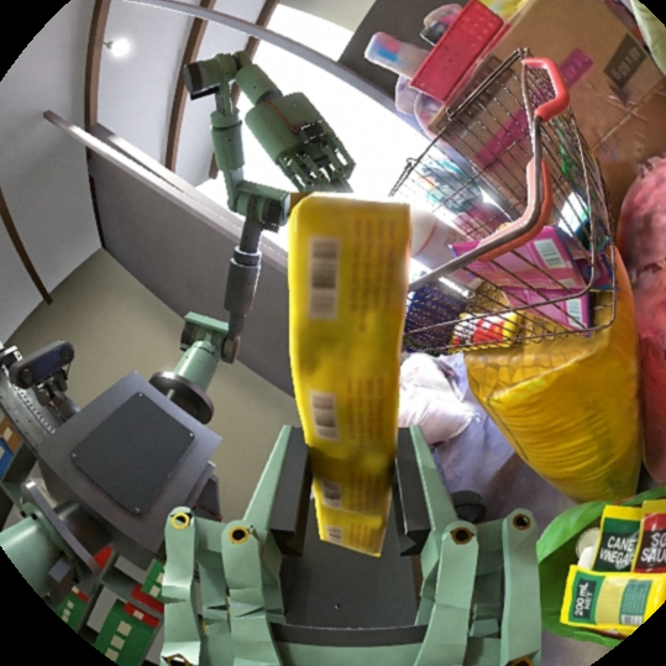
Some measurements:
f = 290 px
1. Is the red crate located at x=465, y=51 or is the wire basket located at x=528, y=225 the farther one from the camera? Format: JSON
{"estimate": "red crate"}
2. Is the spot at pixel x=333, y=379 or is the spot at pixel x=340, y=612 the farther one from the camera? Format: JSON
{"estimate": "spot at pixel x=340, y=612"}
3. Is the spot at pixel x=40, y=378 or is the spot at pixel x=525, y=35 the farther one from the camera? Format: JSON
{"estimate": "spot at pixel x=40, y=378"}
